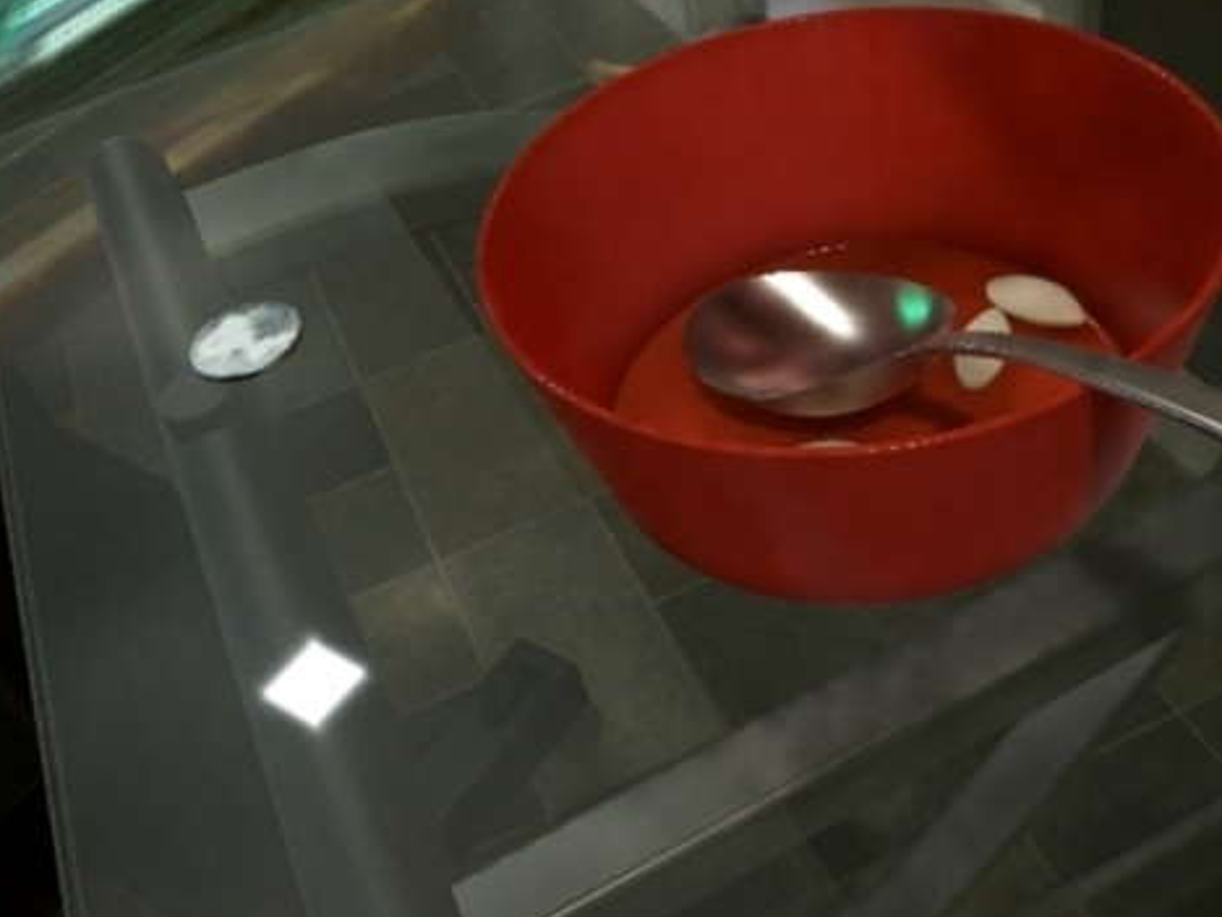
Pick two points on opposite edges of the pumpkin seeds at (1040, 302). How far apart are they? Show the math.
Real size ≈ 1.9 cm
Endpoints: (987, 289), (1083, 313)
Apparent size = √((1083 − 987)² + (313 − 289)²) = 99 px
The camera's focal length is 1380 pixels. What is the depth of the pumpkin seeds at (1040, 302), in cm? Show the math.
Distance from the camera = focal length × real size / apparent size = 1380 × 1.9 / 99 = 26.5 cm
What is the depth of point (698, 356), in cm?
25.9
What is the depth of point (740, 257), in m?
0.281
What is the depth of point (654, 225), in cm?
27.0
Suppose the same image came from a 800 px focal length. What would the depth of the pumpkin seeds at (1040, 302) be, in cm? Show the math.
Distance from the camera = focal length × real size / apparent size = 800 × 1.9 / 99 = 15.4 cm
